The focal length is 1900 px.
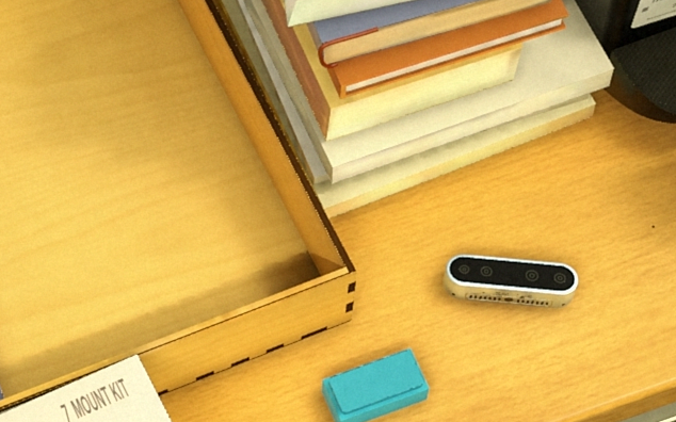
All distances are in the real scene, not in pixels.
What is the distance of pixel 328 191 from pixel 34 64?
9.55 inches

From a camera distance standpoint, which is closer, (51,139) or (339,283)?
(339,283)

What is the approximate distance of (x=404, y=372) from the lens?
1.259 m

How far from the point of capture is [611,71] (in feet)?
4.410

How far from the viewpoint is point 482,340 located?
1.300 metres

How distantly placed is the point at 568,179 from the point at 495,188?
0.053 meters

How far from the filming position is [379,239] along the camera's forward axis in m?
1.334

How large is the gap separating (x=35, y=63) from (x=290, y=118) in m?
0.198

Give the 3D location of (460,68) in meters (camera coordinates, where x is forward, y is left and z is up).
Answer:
(1.291, -0.082, 0.096)

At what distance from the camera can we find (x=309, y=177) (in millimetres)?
1326

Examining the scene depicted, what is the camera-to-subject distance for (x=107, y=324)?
4.222 feet

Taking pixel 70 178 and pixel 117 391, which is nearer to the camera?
pixel 117 391

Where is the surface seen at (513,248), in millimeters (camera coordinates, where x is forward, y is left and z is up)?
(1335, -122, -27)

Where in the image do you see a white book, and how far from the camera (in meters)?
(538, 79), 1.334 meters

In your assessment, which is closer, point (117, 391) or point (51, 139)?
point (117, 391)

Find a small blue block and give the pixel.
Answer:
(371, 396)

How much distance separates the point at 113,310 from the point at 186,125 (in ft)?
0.508

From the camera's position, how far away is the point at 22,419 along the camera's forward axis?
115.9 cm

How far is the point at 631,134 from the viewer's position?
138.3 centimetres
